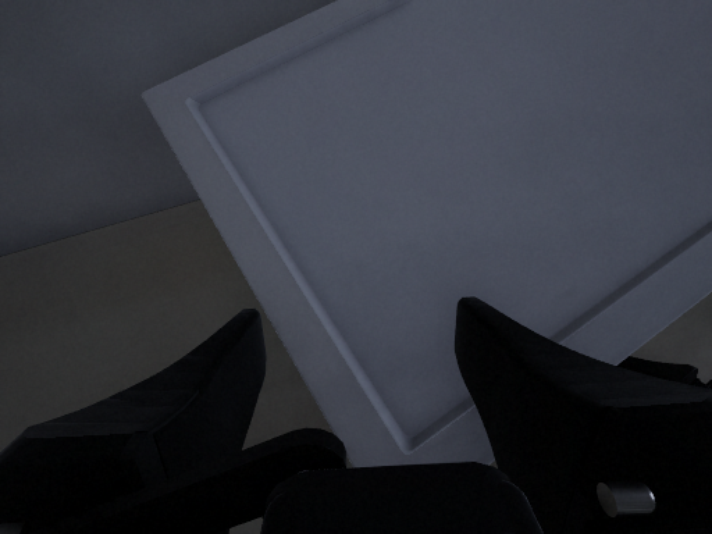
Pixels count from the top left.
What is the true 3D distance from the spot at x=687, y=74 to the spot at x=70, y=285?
Approximately 56.1 centimetres.
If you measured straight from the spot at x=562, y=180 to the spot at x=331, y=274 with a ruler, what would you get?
Approximately 12.2 centimetres.
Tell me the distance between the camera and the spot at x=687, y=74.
Approximately 20.6 centimetres.
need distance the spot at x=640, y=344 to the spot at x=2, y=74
Approximately 41.9 centimetres.
